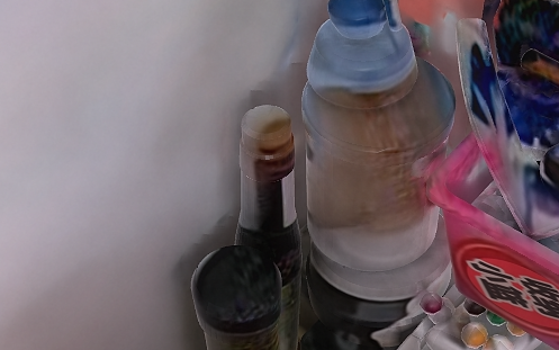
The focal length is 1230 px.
Operator: Camera-to-clear container at (345, 198) range? Reply in plain English.
Robot: The distance from the camera to the clear container at (345, 198) comes out to 802 mm.
Operator: Please determine how far apart the dark flask at (240, 281) and the clear container at (345, 198) are. Reply in plain English.
Robot: The distance separating the dark flask at (240, 281) and the clear container at (345, 198) is roughly 89 mm.
Operator: Need depth of point (11, 64) from the camera. Reply in plain English.
Robot: Looking through the camera, point (11, 64) is about 623 mm away.
Operator: What's nearer the camera in this picture, point (24, 23) or point (226, 50)? Reply in plain English.
Robot: Of point (226, 50) and point (24, 23), the one nearer the lens is point (24, 23).
Operator: At what distance from the camera does the dark flask at (240, 281) appear? Reply in plain English.
Robot: From the viewpoint of this photo, the dark flask at (240, 281) is 814 mm away.
Operator: What's the z-distance of point (327, 287) from the camera? Reply in plain English.
Robot: The camera depth at point (327, 287) is 865 mm.
